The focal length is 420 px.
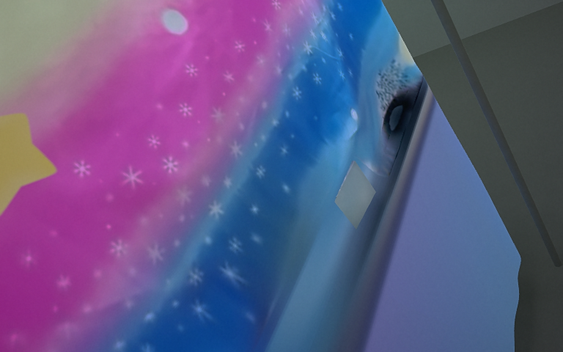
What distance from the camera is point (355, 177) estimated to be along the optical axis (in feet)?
2.018

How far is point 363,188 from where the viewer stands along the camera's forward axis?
627 millimetres

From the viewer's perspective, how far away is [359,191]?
61.8 cm

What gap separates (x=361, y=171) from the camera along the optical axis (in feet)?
2.057

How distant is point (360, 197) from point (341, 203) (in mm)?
47

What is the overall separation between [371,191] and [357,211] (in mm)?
49

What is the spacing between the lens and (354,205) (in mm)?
606

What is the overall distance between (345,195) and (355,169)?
4.7 cm

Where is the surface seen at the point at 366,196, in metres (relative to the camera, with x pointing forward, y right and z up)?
(0.629, 0.128, -0.030)

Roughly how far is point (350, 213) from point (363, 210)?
0.109 feet

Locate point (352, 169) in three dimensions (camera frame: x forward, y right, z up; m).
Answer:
(0.612, 0.104, 0.010)

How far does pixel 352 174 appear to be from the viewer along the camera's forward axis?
24.05 inches

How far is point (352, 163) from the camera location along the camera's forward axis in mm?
617

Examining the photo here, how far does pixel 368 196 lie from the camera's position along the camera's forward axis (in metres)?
0.633

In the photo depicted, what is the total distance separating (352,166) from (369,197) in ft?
0.196

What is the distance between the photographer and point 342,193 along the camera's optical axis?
0.590 meters

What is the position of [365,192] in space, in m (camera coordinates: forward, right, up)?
(0.629, 0.127, -0.025)

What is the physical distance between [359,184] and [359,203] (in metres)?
0.029
